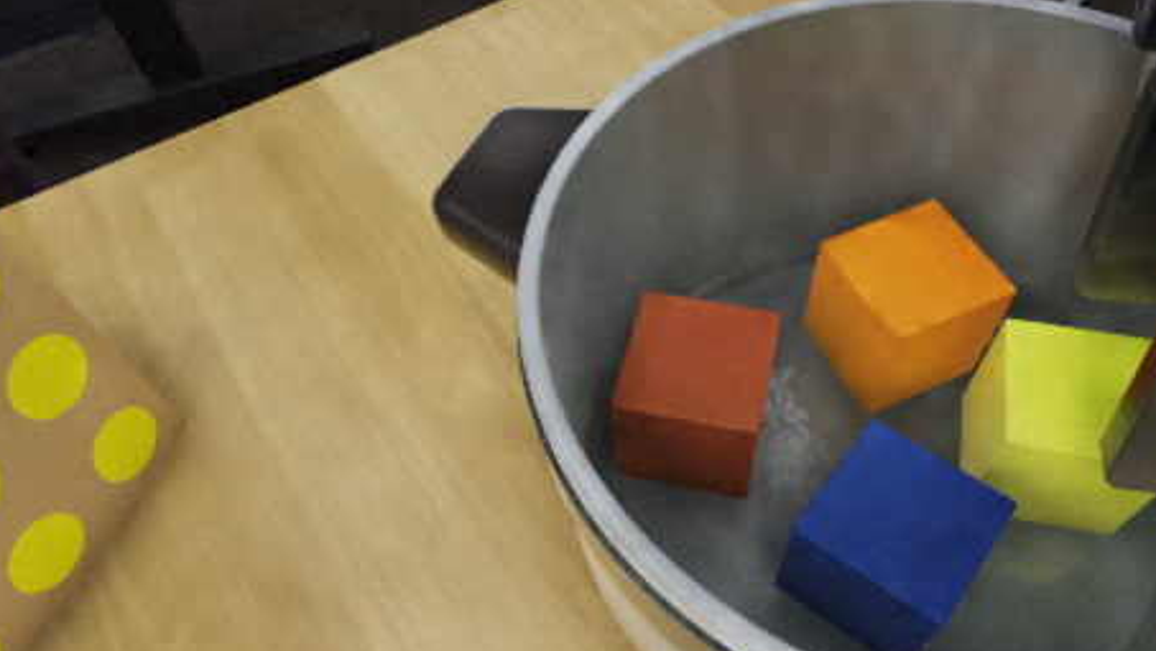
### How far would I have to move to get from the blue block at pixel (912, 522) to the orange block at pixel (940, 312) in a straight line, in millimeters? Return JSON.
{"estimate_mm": 41}

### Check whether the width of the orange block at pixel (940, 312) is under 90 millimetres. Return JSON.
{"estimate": true}

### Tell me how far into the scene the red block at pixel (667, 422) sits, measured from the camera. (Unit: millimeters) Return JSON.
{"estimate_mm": 138}

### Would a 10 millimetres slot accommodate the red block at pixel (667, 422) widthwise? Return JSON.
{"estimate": false}

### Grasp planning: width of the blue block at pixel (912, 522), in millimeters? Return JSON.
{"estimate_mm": 25}

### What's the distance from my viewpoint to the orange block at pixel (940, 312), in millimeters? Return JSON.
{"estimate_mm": 145}

